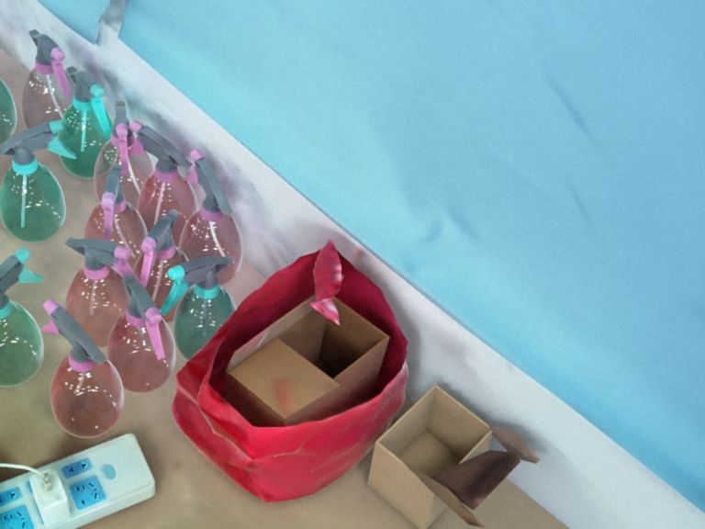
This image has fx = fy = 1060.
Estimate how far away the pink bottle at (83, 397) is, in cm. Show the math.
Real size ≈ 8.9 cm
Edges: (50, 393), (124, 402)
Size in the image = √((124 - 50)² + (402 - 393)²) = 75 px
Distance from the camera = focal length × real size / size in the image = 1060 × 8.9 / 75 = 125.8 cm
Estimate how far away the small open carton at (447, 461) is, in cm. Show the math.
Real size ≈ 15.0 cm
Edges: (403, 515), (483, 420)
Size in the image = √((483 - 403)² + (515 - 420)²) = 124 px
Distance from the camera = focal length × real size / size in the image = 1060 × 15.0 / 124 = 128.2 cm
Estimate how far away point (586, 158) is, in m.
1.01
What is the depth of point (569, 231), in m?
1.08
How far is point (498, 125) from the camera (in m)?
1.07
